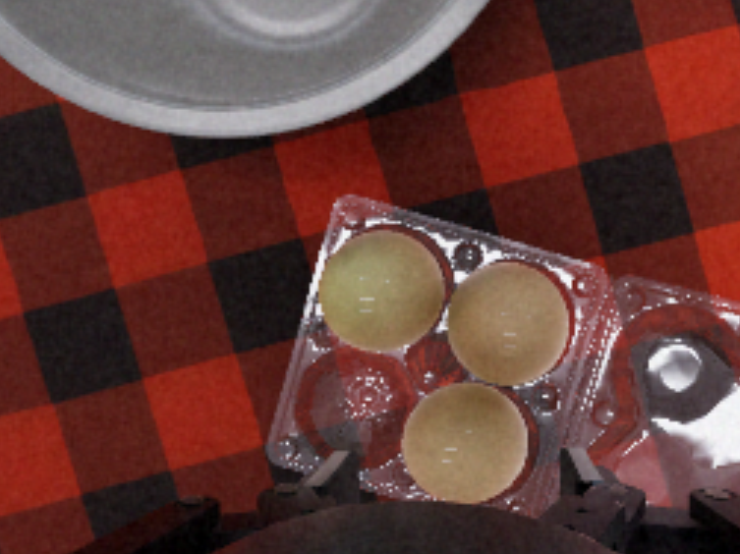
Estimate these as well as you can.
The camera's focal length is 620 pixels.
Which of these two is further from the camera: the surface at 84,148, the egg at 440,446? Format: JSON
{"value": "surface at 84,148"}
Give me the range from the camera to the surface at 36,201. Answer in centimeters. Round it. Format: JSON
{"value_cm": 29}
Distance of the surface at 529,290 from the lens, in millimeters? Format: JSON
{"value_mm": 195}
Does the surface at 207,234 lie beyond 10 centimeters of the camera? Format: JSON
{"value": true}
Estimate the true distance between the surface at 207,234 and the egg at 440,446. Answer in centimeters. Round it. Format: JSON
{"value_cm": 14}
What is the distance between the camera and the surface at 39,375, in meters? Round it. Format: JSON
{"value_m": 0.29}
